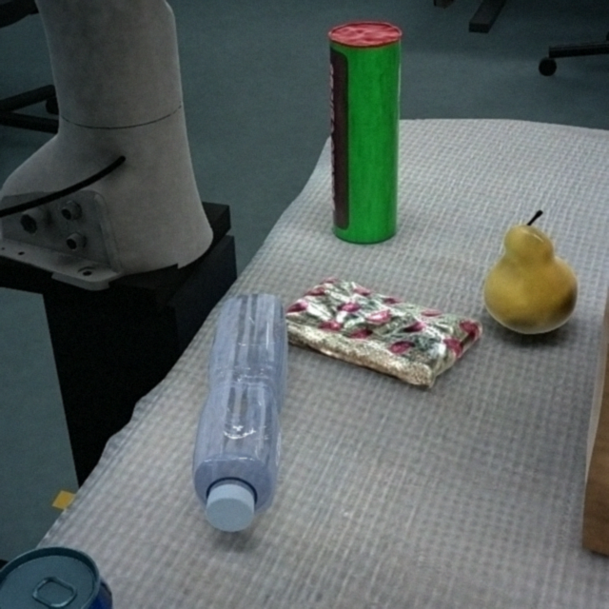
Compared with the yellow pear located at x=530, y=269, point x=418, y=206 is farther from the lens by 24.8 cm.
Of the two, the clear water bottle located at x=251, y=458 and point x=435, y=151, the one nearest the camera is the clear water bottle located at x=251, y=458.
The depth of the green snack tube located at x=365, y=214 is 102.9 cm.
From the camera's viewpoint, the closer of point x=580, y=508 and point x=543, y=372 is point x=580, y=508.
